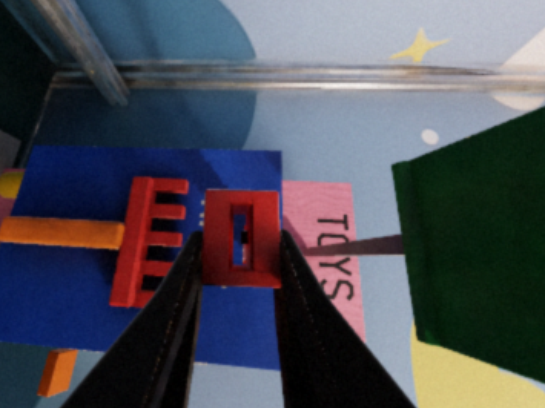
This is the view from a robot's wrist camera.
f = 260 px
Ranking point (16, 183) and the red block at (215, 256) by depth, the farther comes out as point (16, 183).
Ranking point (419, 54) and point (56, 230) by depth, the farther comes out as point (419, 54).
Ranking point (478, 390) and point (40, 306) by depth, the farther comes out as point (478, 390).
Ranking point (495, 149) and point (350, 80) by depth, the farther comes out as point (350, 80).
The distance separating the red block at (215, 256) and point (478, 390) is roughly 39.3 centimeters.
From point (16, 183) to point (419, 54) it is 54.6 centimeters.
